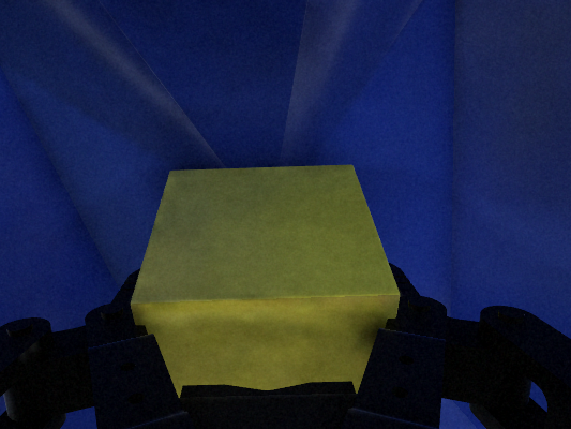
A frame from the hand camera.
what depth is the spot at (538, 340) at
9.6 centimeters
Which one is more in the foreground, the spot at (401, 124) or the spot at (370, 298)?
the spot at (370, 298)
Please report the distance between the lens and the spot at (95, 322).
10.3 centimeters
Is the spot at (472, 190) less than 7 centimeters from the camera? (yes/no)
no
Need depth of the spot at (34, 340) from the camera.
9.5 centimeters
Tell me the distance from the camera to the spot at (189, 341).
10.5 centimeters
